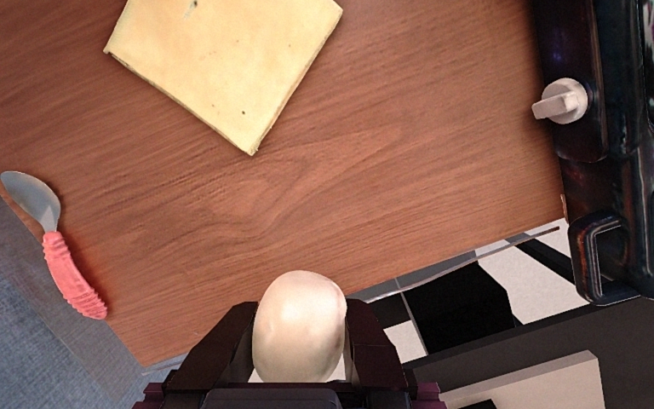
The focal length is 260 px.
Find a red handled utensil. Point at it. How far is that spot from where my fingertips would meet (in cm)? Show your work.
Where the fingertips would meet: pixel (301, 317), depth ≈ 12.7 cm
Red handled utensil: pixel (42, 202), depth ≈ 19.6 cm
Ahead = object depth - fingertip depth = 19.6 - 12.7 = 6.9 cm
Right of the fingertips ≈ -20.4 cm
Down from the fingertips ≈ -5.7 cm
Straight-line distance = sqrt(ahead^2 + right^2 + down^2) = sqrt(6.9^2 + (-20.4)^2 + (-5.7)^2) = 22.3 cm
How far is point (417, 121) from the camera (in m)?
0.180
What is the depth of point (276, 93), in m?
0.166
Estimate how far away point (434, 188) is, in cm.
19.4
